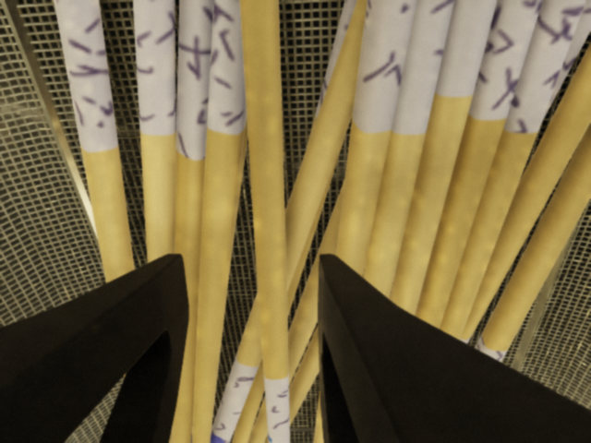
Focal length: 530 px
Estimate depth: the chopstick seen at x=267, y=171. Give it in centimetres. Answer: Approx. 9.8 cm.
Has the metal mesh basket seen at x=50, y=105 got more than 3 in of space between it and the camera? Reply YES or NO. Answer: YES.
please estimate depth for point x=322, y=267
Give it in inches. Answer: Approx. 3.3 in.
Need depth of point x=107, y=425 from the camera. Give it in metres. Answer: Approx. 0.078 m.
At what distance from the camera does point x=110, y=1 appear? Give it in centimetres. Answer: Approx. 9.7 cm.
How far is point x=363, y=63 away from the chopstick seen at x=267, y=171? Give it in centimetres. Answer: Approx. 2.6 cm.
